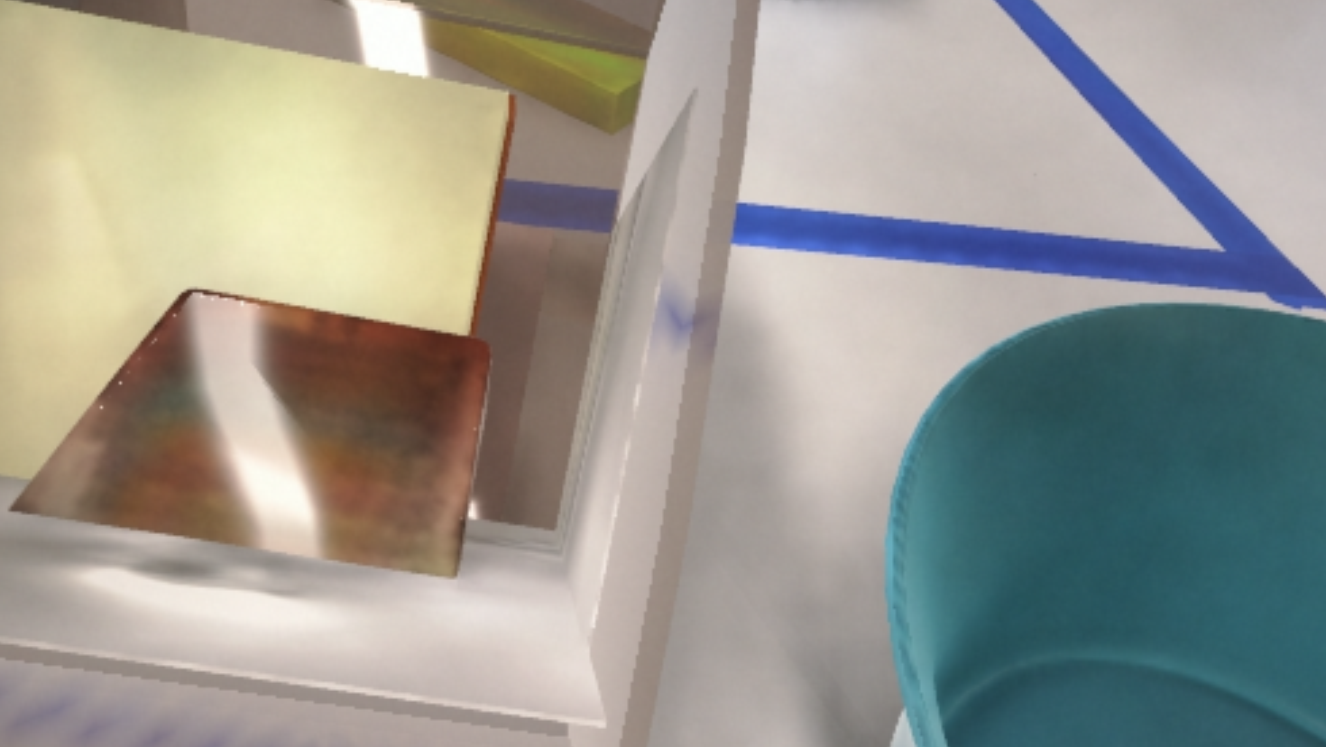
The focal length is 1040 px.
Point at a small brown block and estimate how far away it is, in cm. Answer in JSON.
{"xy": [290, 423], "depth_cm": 13.7}
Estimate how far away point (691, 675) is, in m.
0.191
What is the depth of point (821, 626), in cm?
20.4
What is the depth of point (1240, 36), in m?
0.512
